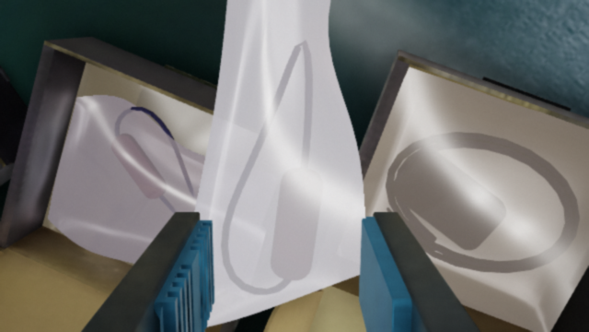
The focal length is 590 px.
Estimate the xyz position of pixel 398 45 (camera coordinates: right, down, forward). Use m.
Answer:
(0.040, -0.047, 0.230)

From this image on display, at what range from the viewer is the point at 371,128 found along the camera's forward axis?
204 mm

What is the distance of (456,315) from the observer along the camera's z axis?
0.283ft

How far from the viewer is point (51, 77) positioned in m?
0.22

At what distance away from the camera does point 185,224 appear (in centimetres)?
12.9

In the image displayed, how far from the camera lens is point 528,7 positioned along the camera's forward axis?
21.9cm

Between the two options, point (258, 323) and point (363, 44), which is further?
point (258, 323)

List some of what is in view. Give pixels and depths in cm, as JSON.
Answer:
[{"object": "plastic packet", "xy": [289, 156], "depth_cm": 12.9}]

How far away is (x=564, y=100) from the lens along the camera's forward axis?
0.23 meters

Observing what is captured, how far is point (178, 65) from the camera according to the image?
246mm

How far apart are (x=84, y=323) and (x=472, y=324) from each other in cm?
18.2

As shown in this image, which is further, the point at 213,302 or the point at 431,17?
the point at 431,17

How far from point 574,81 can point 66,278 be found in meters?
0.21

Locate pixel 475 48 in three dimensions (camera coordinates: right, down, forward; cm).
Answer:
(6.9, -4.5, 22.5)

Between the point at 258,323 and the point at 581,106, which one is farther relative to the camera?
the point at 258,323

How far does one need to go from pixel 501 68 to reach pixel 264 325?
0.490ft

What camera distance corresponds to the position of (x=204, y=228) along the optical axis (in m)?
0.13

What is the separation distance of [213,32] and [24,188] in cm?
9.8
